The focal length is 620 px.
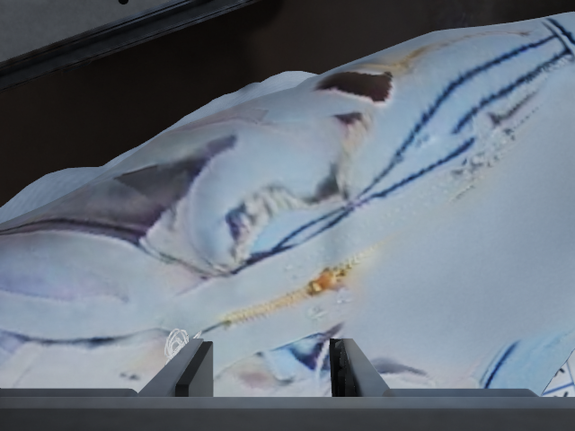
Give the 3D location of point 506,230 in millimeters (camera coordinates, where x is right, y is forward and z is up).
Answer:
(79, 223, -5)

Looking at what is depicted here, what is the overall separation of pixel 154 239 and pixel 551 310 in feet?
0.497

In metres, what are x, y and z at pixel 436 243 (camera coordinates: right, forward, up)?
(0.053, 0.220, -0.010)

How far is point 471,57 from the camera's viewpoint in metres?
0.220

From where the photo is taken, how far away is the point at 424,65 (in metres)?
0.222

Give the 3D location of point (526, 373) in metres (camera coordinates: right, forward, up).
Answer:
(0.093, 0.241, -0.061)

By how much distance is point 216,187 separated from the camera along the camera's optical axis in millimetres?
219

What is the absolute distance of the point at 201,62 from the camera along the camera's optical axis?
3.173 feet

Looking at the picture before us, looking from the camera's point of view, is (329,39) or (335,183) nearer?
(335,183)

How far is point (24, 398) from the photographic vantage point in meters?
0.091

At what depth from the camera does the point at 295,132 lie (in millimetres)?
220

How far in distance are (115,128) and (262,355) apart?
0.818m

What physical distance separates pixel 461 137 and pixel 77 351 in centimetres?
16.4

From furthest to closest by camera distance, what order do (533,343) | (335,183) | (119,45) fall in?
(119,45), (533,343), (335,183)

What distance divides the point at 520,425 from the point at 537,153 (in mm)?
160

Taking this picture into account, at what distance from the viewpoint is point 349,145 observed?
216 millimetres

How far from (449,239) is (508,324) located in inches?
1.73

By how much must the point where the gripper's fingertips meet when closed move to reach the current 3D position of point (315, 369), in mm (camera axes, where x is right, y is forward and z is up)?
(15, 48, -11)

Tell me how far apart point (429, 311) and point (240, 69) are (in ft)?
2.623

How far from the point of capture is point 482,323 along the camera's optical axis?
230 millimetres

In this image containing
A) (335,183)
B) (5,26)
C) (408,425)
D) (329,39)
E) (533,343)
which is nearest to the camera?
(408,425)

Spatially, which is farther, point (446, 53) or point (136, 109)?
point (136, 109)

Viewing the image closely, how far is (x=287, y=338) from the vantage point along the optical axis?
0.227 m

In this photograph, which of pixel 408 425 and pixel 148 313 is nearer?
pixel 408 425

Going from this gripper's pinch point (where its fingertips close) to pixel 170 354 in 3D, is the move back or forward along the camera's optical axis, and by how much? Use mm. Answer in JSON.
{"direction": "forward", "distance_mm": 32}

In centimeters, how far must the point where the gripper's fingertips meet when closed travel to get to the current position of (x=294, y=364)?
4.9

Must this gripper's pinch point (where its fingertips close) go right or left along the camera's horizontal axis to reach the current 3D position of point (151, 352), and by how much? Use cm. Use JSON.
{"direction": "left", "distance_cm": 4.8}
